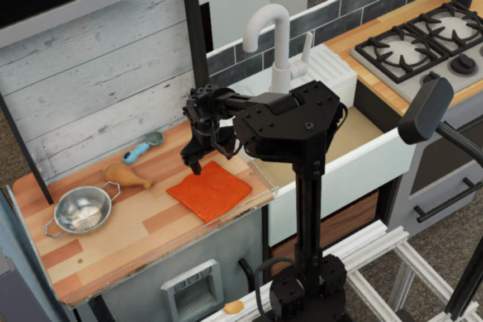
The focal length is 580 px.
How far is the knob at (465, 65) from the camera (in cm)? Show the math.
True size: about 4.6 cm
Edge pixels: (453, 59), (474, 71)
Size in pixels = sqrt((474 - 453)^2 + (71 - 59)^2) = 24 px
Distance = focal length * true size / size in pixels = 580 * 4.6 / 24 = 111.2 cm
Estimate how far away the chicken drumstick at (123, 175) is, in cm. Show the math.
True size: about 9.0 cm
Edge pixels: (104, 170), (152, 183)
Size in pixels = sqrt((152 - 104)^2 + (183 - 170)^2) = 50 px
Distance = focal length * true size / size in pixels = 580 * 9.0 / 50 = 104.4 cm
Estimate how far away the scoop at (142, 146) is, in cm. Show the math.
True size: about 9.1 cm
Edge pixels: (123, 159), (162, 133)
Size in pixels = sqrt((162 - 123)^2 + (159 - 133)^2) = 47 px
Distance = focal length * true size / size in pixels = 580 * 9.1 / 47 = 112.3 cm
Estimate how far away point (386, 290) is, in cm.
144.5
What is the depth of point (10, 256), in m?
0.656
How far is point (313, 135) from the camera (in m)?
0.541
